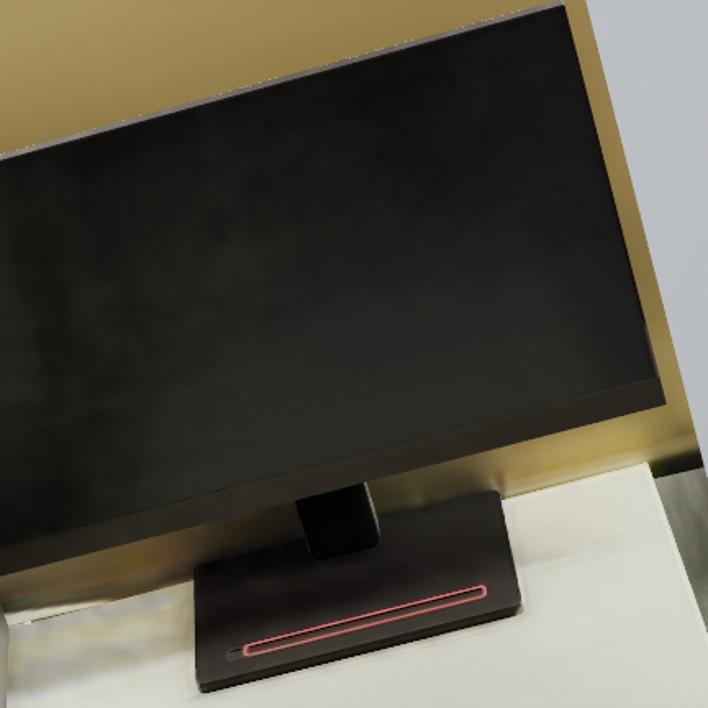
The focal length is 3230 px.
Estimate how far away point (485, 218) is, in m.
2.129
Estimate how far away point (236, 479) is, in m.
2.201
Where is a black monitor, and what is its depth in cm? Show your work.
Position in the image: (344, 320)
Edge pixels: (204, 98), (359, 655)
Apparent size = √((359 - 204)² + (655 - 98)²) = 578 px
Real size ≈ 40.4 cm
Depth = focal length · real size / apparent size = 3230 · 40.4 / 578 = 225.8 cm
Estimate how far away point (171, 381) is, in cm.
217.9
